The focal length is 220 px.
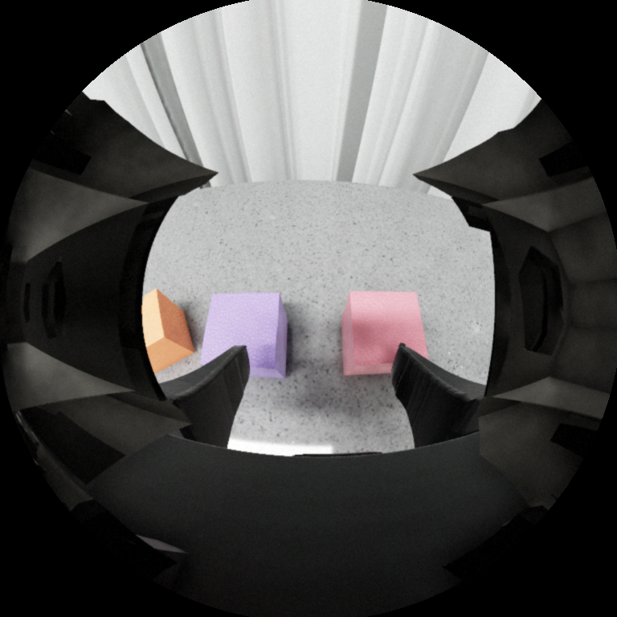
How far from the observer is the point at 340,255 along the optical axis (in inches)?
10.41

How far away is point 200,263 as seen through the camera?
0.874 ft

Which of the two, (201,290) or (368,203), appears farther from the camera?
(368,203)

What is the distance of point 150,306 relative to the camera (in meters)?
0.17

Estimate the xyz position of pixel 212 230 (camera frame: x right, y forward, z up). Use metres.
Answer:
(-0.146, 0.292, 0.118)

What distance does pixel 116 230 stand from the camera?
1.2cm

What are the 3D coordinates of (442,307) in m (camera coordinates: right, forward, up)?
(0.165, 0.232, 0.001)

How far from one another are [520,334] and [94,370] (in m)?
0.04

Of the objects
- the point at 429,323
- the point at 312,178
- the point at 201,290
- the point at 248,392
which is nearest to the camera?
the point at 248,392

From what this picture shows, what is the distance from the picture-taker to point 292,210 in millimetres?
302

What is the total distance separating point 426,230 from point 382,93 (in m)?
0.22

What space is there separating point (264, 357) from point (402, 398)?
97mm

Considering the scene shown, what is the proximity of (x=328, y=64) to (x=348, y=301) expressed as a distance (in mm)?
322

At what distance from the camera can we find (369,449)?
17.2 cm

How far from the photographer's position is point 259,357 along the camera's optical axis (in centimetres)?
15.2

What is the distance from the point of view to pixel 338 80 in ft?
0.58

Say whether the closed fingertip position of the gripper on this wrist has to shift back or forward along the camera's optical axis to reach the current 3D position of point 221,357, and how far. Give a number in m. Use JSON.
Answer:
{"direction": "back", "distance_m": 0.022}

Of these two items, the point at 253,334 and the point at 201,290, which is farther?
the point at 201,290

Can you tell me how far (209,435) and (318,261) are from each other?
0.23 meters

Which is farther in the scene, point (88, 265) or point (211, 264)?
point (211, 264)

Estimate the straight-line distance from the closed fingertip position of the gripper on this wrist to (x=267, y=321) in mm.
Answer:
58

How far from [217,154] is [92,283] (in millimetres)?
427

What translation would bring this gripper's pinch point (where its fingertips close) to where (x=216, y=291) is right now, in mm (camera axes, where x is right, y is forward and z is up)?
(-120, 122, 52)

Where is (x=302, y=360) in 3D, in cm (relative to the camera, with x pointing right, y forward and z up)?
(-0.6, 21.2, -5.2)

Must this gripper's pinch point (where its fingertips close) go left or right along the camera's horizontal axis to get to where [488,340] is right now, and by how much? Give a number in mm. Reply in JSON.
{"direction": "right", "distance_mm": 225}

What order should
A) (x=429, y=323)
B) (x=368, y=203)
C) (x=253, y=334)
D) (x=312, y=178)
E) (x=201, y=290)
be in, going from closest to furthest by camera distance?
(x=253, y=334)
(x=429, y=323)
(x=201, y=290)
(x=368, y=203)
(x=312, y=178)

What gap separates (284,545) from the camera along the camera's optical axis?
0.01m
